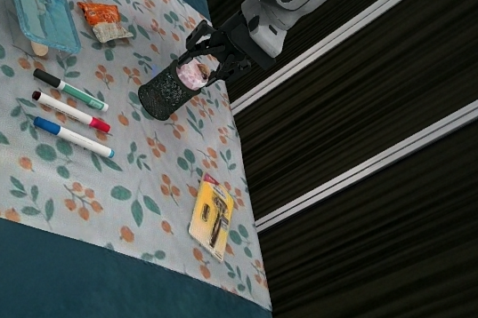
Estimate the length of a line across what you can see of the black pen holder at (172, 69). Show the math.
Real size ≈ 7.9 cm
Edges: (155, 76), (180, 107)
Size in pixels = √((180 - 155)² + (107 - 76)²) = 40 px
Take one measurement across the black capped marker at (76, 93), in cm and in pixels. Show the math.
Real size ≈ 9.8 cm
Edges: (59, 84), (107, 109)
Size in pixels = √((107 - 59)² + (109 - 84)²) = 54 px
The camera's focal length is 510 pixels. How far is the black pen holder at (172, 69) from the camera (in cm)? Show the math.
Distance = focal length × real size / size in pixels = 510 × 7.9 / 40 = 100.7 cm
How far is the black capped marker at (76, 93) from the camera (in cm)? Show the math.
Distance = focal length × real size / size in pixels = 510 × 9.8 / 54 = 92.6 cm
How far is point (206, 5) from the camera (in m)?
1.580
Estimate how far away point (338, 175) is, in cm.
131.4
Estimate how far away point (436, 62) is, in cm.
126.3
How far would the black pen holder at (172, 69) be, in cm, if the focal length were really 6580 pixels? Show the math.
Distance = focal length × real size / size in pixels = 6580 × 7.9 / 40 = 1299.5 cm
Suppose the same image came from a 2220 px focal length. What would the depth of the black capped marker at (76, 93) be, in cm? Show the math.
Distance = focal length × real size / size in pixels = 2220 × 9.8 / 54 = 402.9 cm
